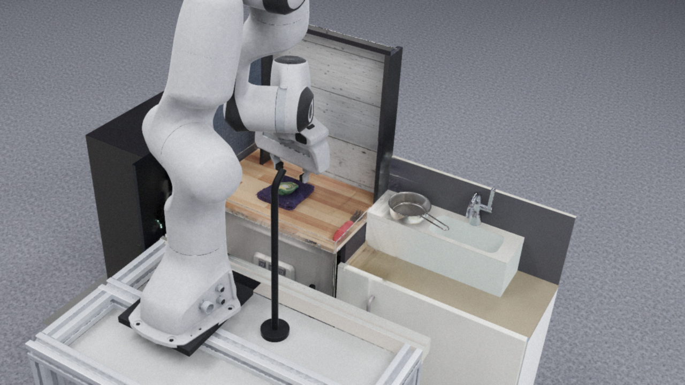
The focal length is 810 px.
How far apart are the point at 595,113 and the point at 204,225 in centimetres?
241.8

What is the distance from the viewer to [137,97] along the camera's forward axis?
3366 mm

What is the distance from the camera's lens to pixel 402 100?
3452mm

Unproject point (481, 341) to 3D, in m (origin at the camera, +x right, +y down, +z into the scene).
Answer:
(0.297, 0.319, 1.723)

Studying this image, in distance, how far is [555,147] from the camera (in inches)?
125.20

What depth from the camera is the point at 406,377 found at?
150.2 centimetres

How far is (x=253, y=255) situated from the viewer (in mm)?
1926

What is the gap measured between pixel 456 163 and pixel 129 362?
1790mm

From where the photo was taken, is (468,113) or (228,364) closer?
(228,364)

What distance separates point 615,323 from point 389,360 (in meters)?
1.070

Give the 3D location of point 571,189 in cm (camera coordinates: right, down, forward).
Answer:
(83.3, -1.3, 293.7)

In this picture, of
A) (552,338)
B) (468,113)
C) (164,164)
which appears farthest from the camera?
(468,113)

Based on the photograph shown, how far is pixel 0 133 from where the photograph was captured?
3077mm

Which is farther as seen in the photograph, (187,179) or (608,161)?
(608,161)

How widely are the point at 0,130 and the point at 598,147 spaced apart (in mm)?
2325

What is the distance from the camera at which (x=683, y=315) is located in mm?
2395

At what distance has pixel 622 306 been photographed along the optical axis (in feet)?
7.934
